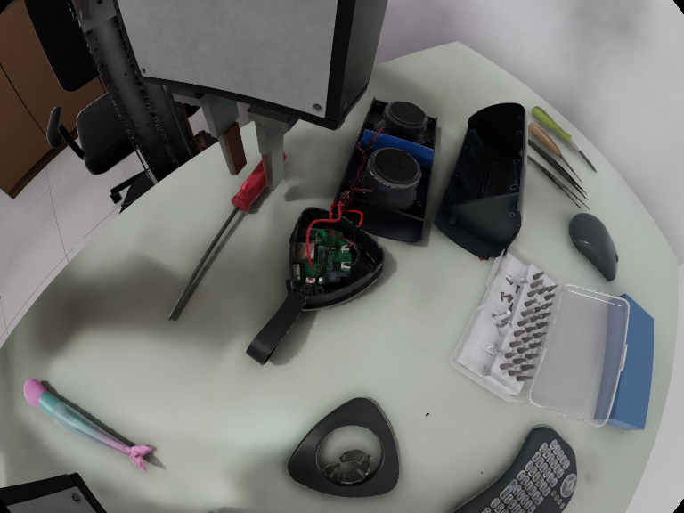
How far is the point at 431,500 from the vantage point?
150 mm

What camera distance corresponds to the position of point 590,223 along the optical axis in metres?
0.247

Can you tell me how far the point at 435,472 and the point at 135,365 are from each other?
0.759ft

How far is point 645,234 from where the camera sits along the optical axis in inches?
11.96

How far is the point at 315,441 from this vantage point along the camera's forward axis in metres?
0.157

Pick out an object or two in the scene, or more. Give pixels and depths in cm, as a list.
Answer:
- black triangular ring (373, 417): 16.8 cm
- black curved cover (468, 213): 22.1 cm
- dark grey mouse (584, 240): 24.1 cm
- white bit case (557, 365): 17.8 cm

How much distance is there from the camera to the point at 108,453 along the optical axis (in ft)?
0.429

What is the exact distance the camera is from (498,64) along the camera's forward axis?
423 mm

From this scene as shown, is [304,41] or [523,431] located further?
[523,431]

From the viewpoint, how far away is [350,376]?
0.605ft

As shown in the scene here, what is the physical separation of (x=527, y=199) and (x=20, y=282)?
191.9 cm

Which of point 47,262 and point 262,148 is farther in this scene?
point 47,262

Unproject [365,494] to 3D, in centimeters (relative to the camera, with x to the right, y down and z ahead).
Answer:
(1.6, 15.8, 14.5)

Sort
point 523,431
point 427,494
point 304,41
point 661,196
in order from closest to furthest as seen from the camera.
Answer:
point 304,41, point 427,494, point 523,431, point 661,196

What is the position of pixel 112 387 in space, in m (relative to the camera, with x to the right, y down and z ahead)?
(-0.173, 0.099, 0.154)

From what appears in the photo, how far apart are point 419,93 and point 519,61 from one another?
287 millimetres

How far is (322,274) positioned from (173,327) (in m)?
0.118

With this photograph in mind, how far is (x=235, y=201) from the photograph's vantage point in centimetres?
21.3
